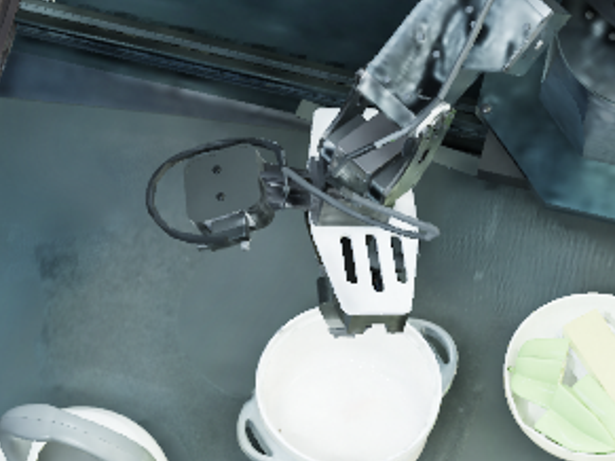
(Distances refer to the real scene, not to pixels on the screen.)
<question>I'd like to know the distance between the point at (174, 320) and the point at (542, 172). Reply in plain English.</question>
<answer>Best guess: 0.26 m.</answer>
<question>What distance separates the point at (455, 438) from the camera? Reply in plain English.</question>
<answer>The depth is 2.27 m.</answer>
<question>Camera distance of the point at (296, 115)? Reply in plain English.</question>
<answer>Approximately 2.38 m.</answer>
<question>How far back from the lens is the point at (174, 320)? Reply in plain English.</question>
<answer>The point at (174, 320) sits about 2.31 m away.</answer>
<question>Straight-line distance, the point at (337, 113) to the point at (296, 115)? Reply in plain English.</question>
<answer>I'd say 0.19 m.</answer>
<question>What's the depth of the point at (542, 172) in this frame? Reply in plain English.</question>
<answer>It's roughly 2.33 m from the lens.</answer>
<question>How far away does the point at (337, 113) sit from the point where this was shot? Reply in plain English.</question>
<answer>Looks like 2.20 m.</answer>
